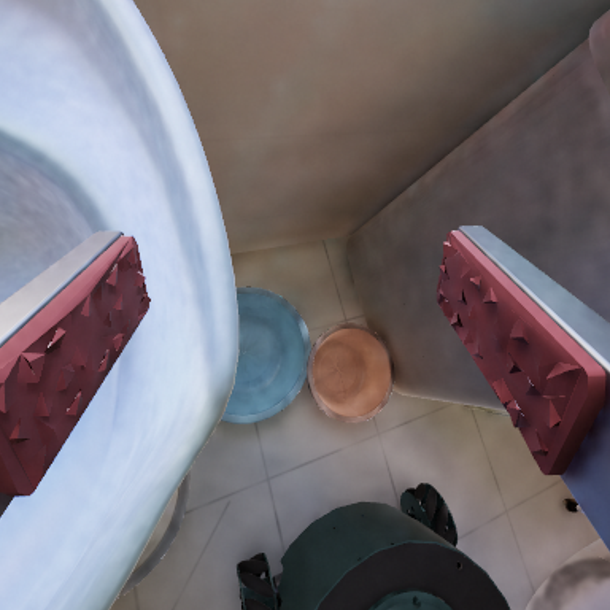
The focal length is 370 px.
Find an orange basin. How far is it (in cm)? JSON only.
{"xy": [359, 394], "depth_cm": 97.2}
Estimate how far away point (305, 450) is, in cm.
91.1
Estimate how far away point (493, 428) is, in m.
1.07
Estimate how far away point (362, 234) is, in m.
0.96
